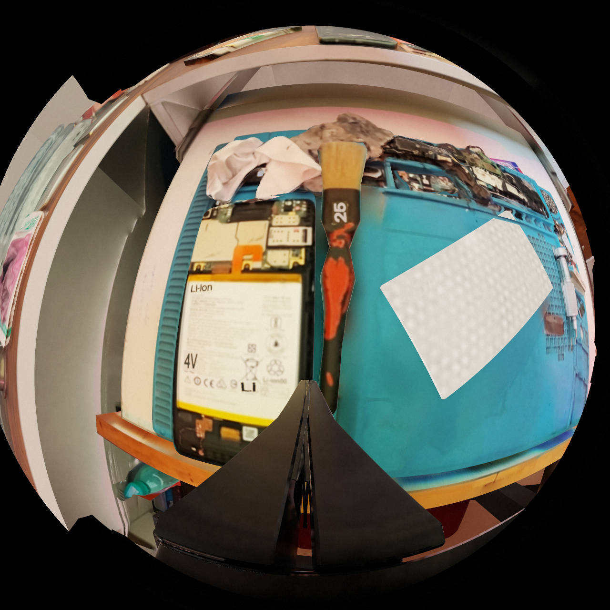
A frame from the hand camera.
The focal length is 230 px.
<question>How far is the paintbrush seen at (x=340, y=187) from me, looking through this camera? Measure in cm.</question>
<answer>approx. 14.8 centimeters</answer>
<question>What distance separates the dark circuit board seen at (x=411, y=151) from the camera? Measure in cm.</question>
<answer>approx. 16.7 centimeters</answer>
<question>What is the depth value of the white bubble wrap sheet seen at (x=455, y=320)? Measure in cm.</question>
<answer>approx. 13.3 centimeters</answer>
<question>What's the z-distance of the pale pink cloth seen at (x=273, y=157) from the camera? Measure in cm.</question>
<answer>approx. 17.0 centimeters</answer>
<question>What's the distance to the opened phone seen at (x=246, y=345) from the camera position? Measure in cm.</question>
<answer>approx. 13.8 centimeters</answer>
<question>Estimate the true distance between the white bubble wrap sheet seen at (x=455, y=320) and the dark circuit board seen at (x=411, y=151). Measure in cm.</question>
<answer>approx. 16.3 centimeters</answer>
